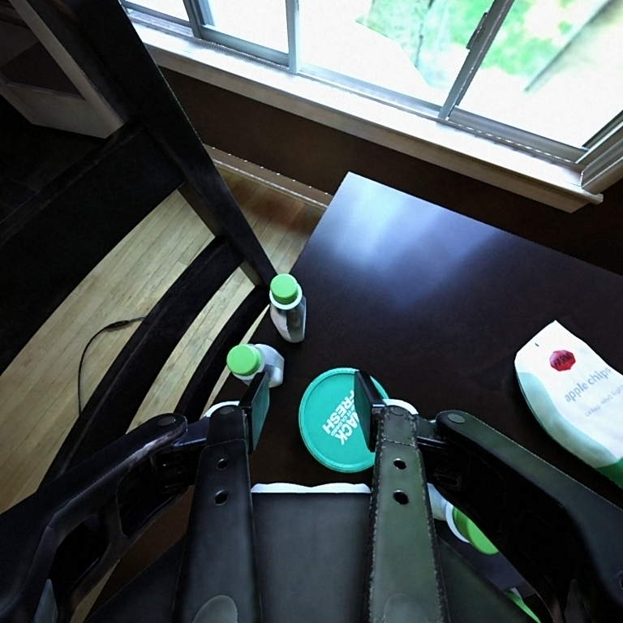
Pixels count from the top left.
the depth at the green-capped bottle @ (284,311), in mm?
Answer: 239 mm
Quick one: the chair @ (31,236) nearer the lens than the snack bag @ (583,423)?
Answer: yes
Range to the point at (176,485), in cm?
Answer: 7.5 cm
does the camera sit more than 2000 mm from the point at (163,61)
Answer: no
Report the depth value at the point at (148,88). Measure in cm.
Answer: 16.3 cm
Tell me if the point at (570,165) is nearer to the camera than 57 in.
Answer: yes
